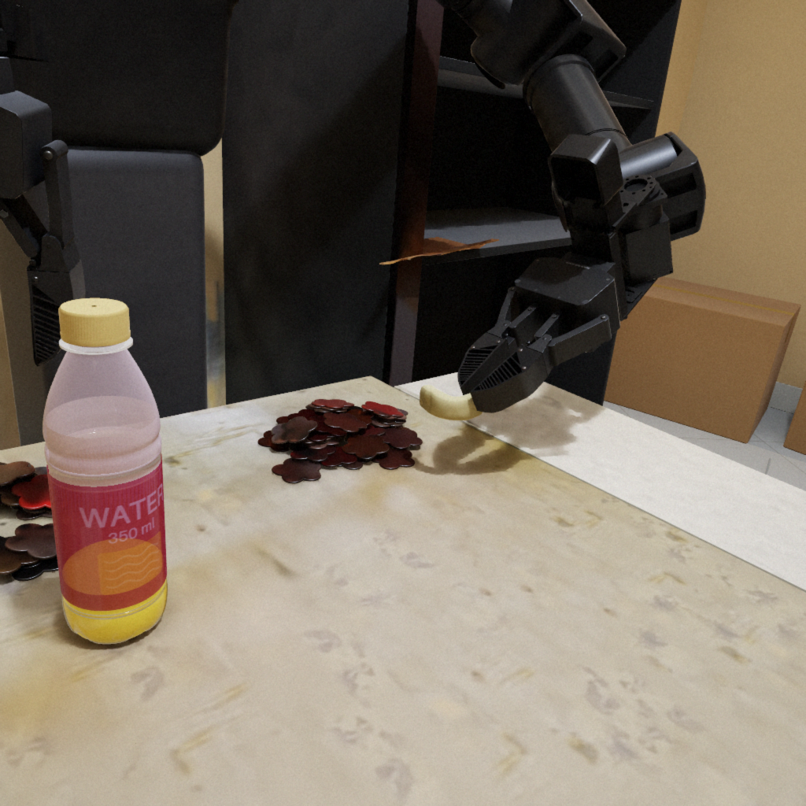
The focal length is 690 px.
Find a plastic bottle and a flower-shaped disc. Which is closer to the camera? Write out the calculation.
Plastic bottle: at (123, 416), depth ≈ 32.5 cm
Flower-shaped disc: at (297, 429), depth ≈ 59.9 cm
Depths: 32.5 < 59.9
Closer: plastic bottle
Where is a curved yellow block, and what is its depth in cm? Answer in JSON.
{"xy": [464, 408], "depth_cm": 55.2}
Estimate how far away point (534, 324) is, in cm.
59.9
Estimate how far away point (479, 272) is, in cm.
182.5
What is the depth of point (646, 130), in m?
1.548
